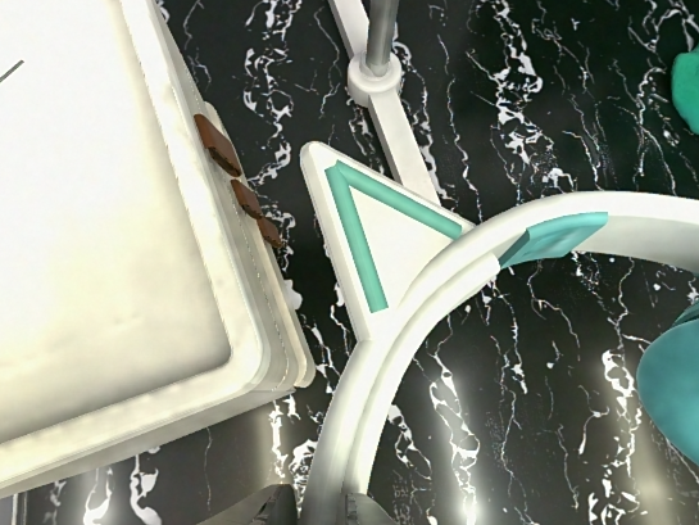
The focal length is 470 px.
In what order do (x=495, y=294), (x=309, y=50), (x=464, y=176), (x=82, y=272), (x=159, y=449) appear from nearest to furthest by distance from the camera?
1. (x=82, y=272)
2. (x=159, y=449)
3. (x=495, y=294)
4. (x=464, y=176)
5. (x=309, y=50)

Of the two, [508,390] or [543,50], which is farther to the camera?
[543,50]

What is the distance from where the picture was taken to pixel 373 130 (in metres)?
0.501

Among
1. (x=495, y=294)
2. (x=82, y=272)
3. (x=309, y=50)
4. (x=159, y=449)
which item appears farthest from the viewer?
(x=309, y=50)

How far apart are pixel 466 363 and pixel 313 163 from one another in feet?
1.220

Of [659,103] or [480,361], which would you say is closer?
[480,361]

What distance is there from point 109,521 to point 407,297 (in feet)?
1.382

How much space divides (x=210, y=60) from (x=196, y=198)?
0.383 m

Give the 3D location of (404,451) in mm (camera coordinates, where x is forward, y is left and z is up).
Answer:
(417, -49, -169)

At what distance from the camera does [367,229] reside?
10.7 cm

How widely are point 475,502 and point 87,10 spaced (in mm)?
454

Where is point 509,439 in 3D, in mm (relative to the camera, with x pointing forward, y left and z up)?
(421, -145, -160)

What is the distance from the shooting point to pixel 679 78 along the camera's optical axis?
505 millimetres

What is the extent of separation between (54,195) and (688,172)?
57.4cm

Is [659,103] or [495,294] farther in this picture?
[659,103]

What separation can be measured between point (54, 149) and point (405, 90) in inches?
14.91

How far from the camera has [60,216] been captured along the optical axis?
0.715 ft

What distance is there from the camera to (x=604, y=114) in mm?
511

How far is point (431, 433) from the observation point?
42.2cm

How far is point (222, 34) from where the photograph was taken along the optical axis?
0.529 metres

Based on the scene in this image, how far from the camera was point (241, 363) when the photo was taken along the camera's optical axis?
183 millimetres

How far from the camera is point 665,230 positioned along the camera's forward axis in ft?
0.424

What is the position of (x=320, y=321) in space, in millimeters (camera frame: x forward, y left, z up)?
(446, 28, -57)
